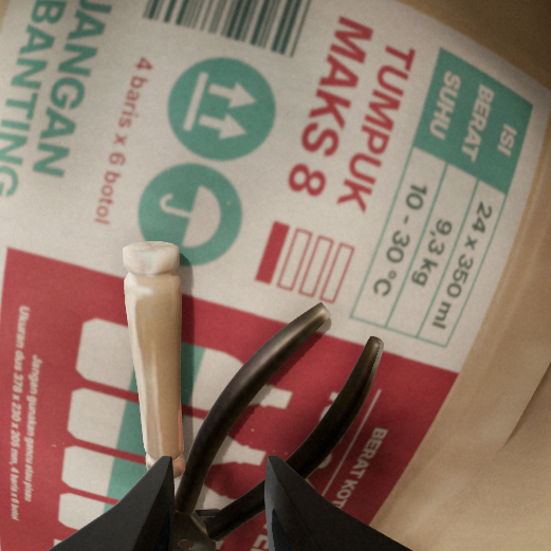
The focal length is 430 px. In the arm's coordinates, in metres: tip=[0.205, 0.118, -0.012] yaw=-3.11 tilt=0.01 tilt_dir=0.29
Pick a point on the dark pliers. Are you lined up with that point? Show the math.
Dark pliers: pixel (186, 550)
Spot straight below the gripper: (218, 411)
Offset right in the image ≈ -0.014 m
Offset up in the image ≈ -0.073 m
Image right, in the arm's axes = (cos(yaw), sin(yaw)) = (cos(-3.11), sin(-3.11)) = (-1.000, -0.032)
Image up, in the arm's axes = (-sin(yaw), cos(yaw)) = (0.032, -1.000)
Move = offset right × image right + offset up × image up = -0.014 × (-1.000, -0.032) + (-0.073) × (0.032, -1.000) = (0.012, 0.073) m
Goal = tip + move = (0.205, 0.118) + (0.012, 0.073) = (0.217, 0.191) m
Distance to move = √(0.012² + 0.073²) = 0.074 m
Lined up (within 0.02 m)? 0.074 ≥ 0.02, so no
